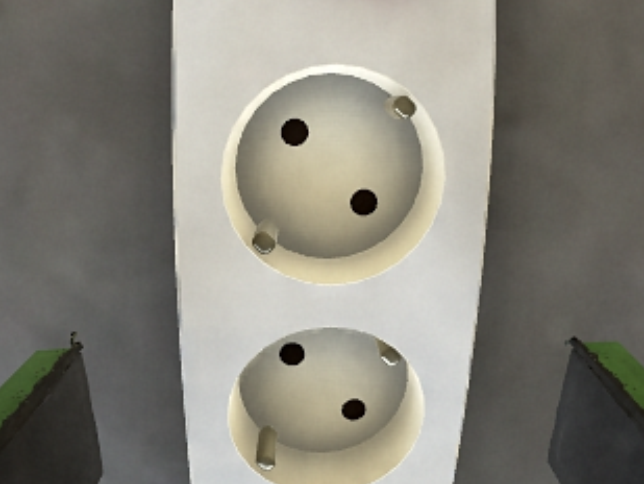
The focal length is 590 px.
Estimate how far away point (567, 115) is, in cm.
12.5
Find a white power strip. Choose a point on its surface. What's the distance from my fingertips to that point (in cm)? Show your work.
Where the fingertips would meet: pixel (328, 378), depth ~ 9.8 cm
White power strip: pixel (394, 132), depth ~ 10.6 cm
Ahead = object depth - fingertip depth = 10.6 - 9.8 = 0.8 cm
Right of the fingertips ~ 1.3 cm
Down from the fingertips ~ -4.3 cm
Distance = sqrt(ahead**2 + right**2 + down**2) = sqrt(0.8**2 + 1.3**2 + (-4.3)**2) = 4.6 cm
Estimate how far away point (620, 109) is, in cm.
12.4
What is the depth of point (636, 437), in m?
0.063
